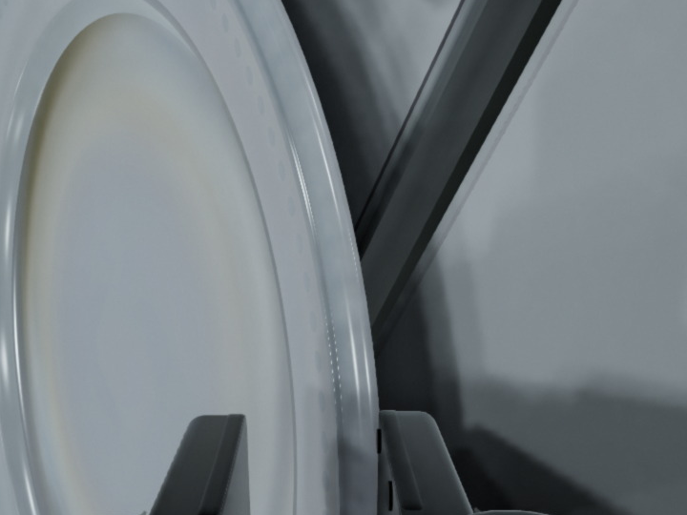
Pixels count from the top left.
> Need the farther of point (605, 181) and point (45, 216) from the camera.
point (45, 216)
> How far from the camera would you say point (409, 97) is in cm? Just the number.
12.3
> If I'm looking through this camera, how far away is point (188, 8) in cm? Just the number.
14.9
